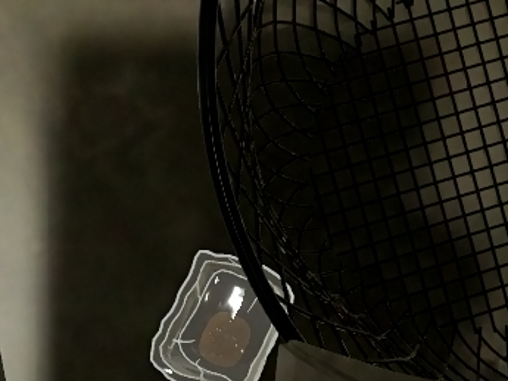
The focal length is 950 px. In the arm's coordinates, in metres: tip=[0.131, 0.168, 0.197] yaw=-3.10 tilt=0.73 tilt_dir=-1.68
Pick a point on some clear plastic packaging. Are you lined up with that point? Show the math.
Clear plastic packaging: at (193, 336)
Spot straight below the gripper: (94, 307)
Error right in the picture: about 0.026 m
Error up in the picture: about -0.007 m
Picture right, in the arm's axes = (cos(yaw), sin(yaw)) = (cos(-3.10), sin(-3.10)) = (-0.999, -0.042)
Picture up, in the arm's axes = (-sin(yaw), cos(yaw)) = (0.042, -0.999)
Move = error right * picture right + error up * picture up = 0.026 * (-0.999, -0.042) + (-0.007) * (0.042, -0.999) = (-0.026, 0.006) m
Goal = tip + move = (0.131, 0.168) + (-0.026, 0.006) = (0.105, 0.174) m
Distance to move = sqrt((-0.026)^2 + 0.006^2) = 0.027 m
Lined up (within 0.02 m)? 0.027 >= 0.02, so no
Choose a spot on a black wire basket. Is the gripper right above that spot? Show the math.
Black wire basket: at (206, 44)
Spot straight below the gripper: (94, 307)
Error right in the picture: about 0.015 m
Error up in the picture: about 0.052 m
Picture right, in the arm's axes = (cos(yaw), sin(yaw)) = (cos(-3.10), sin(-3.10)) = (-0.999, -0.042)
Picture up, in the arm's axes = (-sin(yaw), cos(yaw)) = (0.042, -0.999)
Move = error right * picture right + error up * picture up = 0.015 * (-0.999, -0.042) + 0.052 * (0.042, -0.999) = (-0.013, -0.053) m
Goal = tip + move = (0.131, 0.168) + (-0.013, -0.053) = (0.118, 0.115) m
Distance to move = sqrt((-0.013)^2 + (-0.053)^2) = 0.055 m
Lined up (within 0.02 m)? 0.055 >= 0.02, so no
